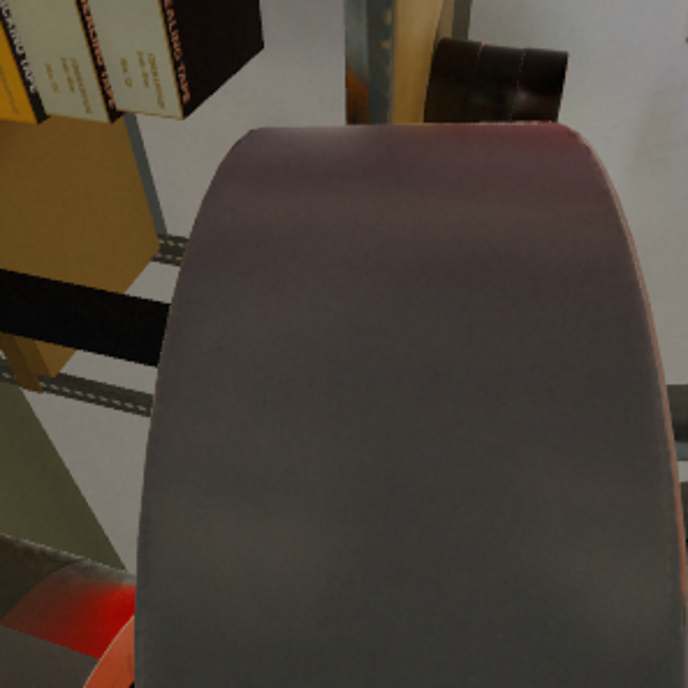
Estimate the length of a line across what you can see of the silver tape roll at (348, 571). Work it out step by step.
Physical size ≈ 5.1 cm
Edge pixels: (144, 479), (678, 479)
Size in pixels = 678 − 144 = 534 px
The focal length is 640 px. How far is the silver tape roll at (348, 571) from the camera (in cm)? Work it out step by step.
Distance from the camera = focal length × physical size ÷ size in pixels = 640 × 5.1 ÷ 534 = 6.1 cm
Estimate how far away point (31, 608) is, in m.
0.283
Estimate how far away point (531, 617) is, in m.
0.059
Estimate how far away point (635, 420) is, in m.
0.062
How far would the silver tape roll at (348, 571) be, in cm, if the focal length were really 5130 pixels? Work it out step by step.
Distance from the camera = focal length × physical size ÷ size in pixels = 5130 × 5.1 ÷ 534 = 49.0 cm
